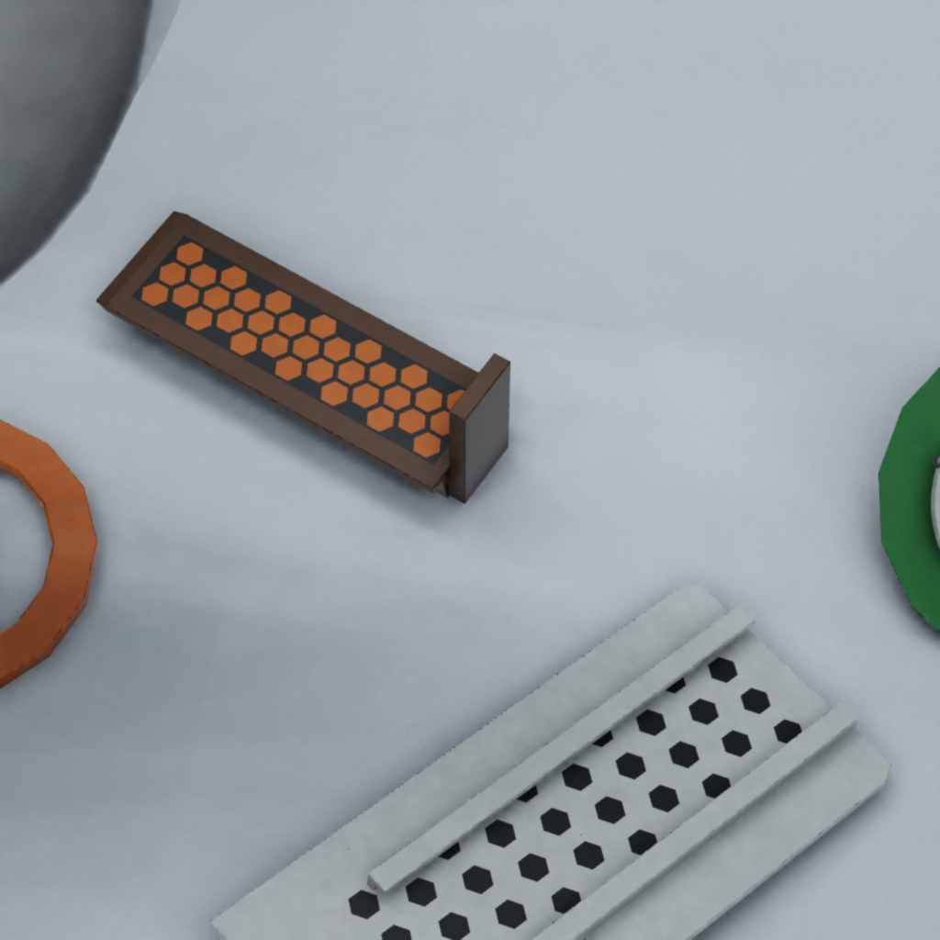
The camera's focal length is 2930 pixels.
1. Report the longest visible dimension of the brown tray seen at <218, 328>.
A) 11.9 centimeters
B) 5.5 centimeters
A
